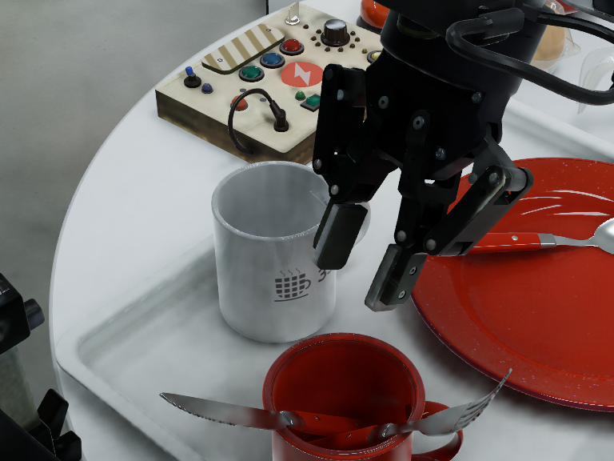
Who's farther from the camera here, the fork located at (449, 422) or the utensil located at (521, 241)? The utensil, I'd say.
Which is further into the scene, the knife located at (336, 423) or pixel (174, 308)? It would be pixel (174, 308).
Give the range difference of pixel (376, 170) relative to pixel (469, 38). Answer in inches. Close to 5.9 inches.
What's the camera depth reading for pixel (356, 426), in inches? Approximately 26.2 inches.
